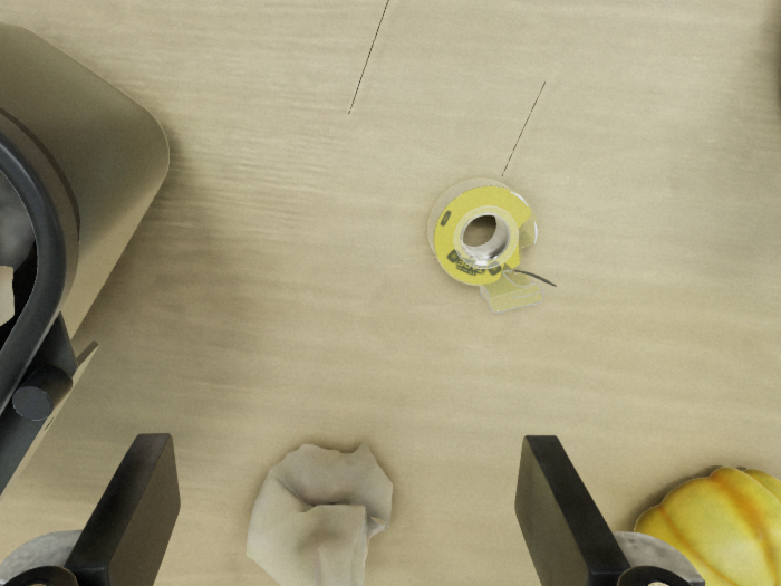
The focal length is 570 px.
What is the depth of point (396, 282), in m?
0.324
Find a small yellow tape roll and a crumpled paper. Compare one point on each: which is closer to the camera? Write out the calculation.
Small yellow tape roll: at (442, 223), depth ≈ 29.0 cm
Crumpled paper: at (325, 537), depth ≈ 32.8 cm
Depths: 29.0 < 32.8
Closer to the camera: small yellow tape roll
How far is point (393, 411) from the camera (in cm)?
35.5
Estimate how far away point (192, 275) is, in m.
0.320
